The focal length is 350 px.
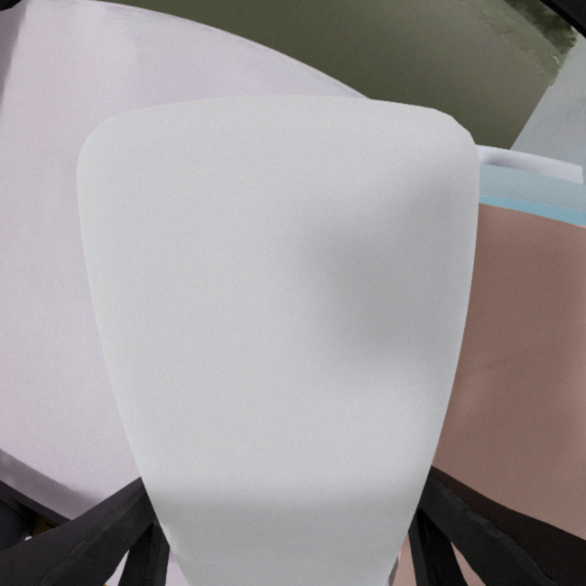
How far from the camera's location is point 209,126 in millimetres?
44

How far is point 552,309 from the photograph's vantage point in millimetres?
90

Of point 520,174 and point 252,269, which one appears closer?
point 252,269

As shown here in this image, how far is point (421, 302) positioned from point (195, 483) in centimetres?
5.4

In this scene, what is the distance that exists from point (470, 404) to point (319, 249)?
0.282ft

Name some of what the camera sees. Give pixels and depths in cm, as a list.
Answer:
- white case [308,442]: 5.8 cm

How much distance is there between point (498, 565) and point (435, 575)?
3.4cm

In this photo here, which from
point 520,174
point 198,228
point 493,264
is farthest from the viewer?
point 520,174

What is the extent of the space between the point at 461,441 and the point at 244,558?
0.084m

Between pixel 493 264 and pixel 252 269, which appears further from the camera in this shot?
pixel 493 264

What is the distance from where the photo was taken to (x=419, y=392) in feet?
0.187

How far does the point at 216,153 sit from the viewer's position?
0.146 ft

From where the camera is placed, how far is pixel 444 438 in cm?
10.4

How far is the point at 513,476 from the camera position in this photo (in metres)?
0.114

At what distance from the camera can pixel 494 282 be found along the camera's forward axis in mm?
87

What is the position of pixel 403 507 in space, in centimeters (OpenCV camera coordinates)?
(2.6, 4.9, 6.6)

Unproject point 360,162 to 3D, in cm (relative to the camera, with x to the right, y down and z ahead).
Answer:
(0.9, -1.9, 4.6)

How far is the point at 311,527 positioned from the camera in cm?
6.5
